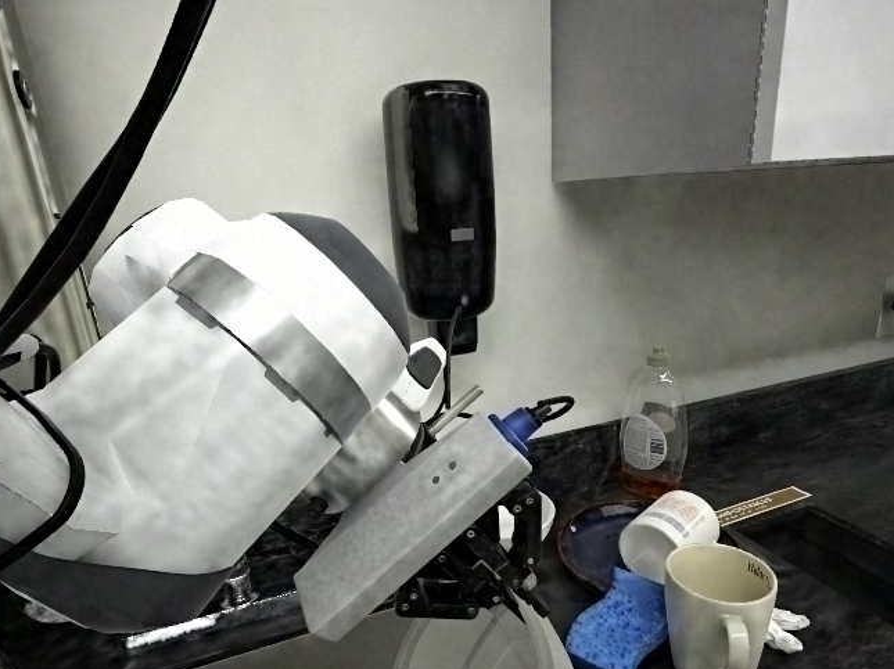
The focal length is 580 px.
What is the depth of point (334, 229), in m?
0.233
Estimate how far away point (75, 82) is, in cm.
54.8
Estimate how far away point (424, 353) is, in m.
0.377
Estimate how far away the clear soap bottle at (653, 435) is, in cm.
87.7
